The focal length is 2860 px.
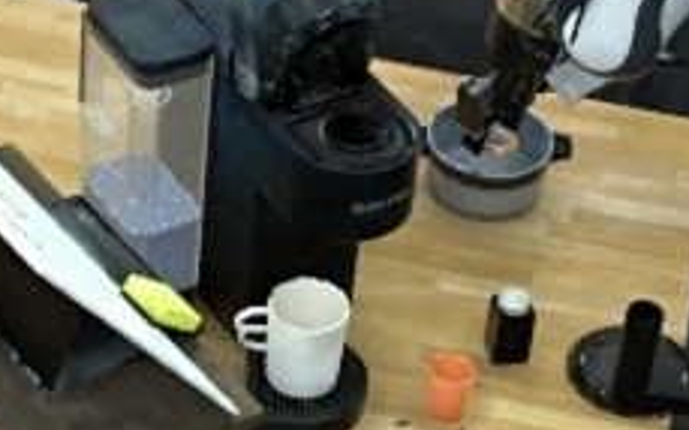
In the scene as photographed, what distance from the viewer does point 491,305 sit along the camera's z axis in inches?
103.76

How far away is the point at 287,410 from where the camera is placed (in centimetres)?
257.5

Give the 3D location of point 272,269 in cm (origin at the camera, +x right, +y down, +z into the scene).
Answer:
(-6.5, 4.9, 259.2)

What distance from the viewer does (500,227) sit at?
2.81 meters

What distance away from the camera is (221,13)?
2513mm

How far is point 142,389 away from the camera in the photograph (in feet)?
7.54

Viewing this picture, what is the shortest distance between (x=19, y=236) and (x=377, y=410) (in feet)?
1.90

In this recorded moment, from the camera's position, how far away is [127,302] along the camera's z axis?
2.32m

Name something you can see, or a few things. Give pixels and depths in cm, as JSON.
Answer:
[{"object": "yellow block", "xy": [176, 317], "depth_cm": 231.2}, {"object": "black coffee machine", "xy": [305, 215], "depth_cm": 245.5}, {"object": "white sign board", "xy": [43, 320], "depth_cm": 228.0}, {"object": "white mug", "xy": [305, 347], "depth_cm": 250.6}]

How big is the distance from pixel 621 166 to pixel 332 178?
0.56 metres

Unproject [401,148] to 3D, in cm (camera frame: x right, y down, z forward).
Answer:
(4.9, -5.6, 244.8)

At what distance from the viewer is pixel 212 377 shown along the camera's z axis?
2315mm

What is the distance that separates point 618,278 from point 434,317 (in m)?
0.19

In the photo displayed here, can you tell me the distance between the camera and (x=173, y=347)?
2298mm

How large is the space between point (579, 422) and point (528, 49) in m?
0.35
